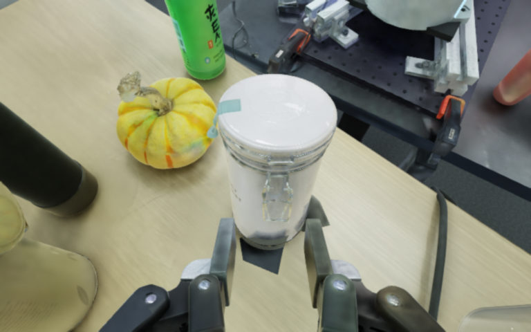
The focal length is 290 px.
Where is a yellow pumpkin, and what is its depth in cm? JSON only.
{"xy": [177, 130], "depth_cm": 34.1}
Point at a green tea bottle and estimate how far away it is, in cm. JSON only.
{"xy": [193, 48], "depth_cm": 40.6}
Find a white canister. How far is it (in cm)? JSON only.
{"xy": [274, 184], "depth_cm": 23.1}
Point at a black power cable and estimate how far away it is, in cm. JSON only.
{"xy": [435, 310], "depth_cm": 29.5}
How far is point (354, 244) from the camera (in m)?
0.347
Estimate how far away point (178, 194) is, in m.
0.376
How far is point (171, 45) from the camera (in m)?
0.501
